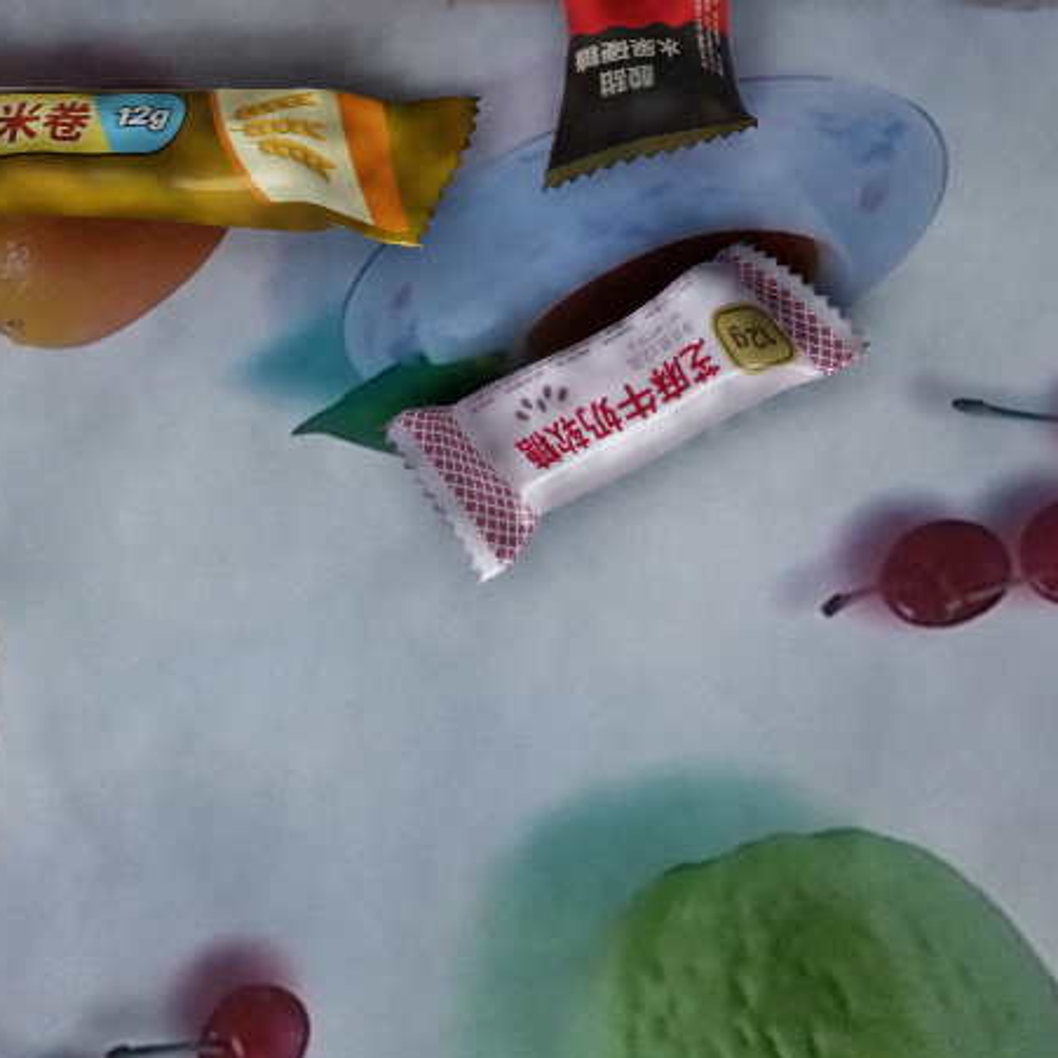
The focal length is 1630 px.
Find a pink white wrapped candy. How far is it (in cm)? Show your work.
Location: (735, 327)
Edge pixels: (434, 502), (805, 284)
Span in the image = √((805 - 434)² + (502 - 284)²) = 430 px
Actual span ≈ 7.5 cm
Depth = focal length × actual span / span in the image = 1630 × 7.5 / 430 = 28.4 cm
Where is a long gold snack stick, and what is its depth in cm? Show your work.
Location: (245, 165)
Edge pixels: (151, 220), (156, 89)
Span in the image = √((156 - 151)² + (220 - 89)²) = 131 px
Actual span ≈ 2.6 cm
Depth = focal length × actual span / span in the image = 1630 × 2.6 / 131 = 32.4 cm
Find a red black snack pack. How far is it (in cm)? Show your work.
Location: (650, 76)
Edge pixels: (563, 97), (741, 97)
Span in the image = 741 - 563 = 178 px
Actual span ≈ 3.3 cm
Depth = focal length × actual span / span in the image = 1630 × 3.3 / 178 = 30.2 cm
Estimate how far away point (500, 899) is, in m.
0.265
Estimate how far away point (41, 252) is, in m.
0.350
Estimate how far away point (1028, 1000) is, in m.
0.235
